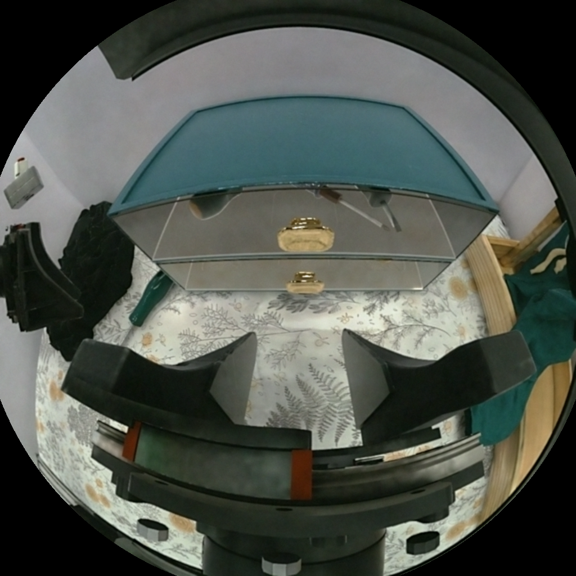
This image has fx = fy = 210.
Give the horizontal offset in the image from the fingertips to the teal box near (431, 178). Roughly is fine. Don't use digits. ten centimetres right
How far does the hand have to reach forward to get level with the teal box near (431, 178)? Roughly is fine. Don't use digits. six centimetres
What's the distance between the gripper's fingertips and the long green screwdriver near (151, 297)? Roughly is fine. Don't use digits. twenty-two centimetres
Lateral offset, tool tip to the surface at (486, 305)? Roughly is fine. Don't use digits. twenty-nine centimetres right
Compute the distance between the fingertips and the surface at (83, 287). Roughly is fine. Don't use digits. forty-one centimetres
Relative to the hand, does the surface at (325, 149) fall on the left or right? right
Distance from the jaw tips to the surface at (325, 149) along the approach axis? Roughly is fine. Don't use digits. nine centimetres
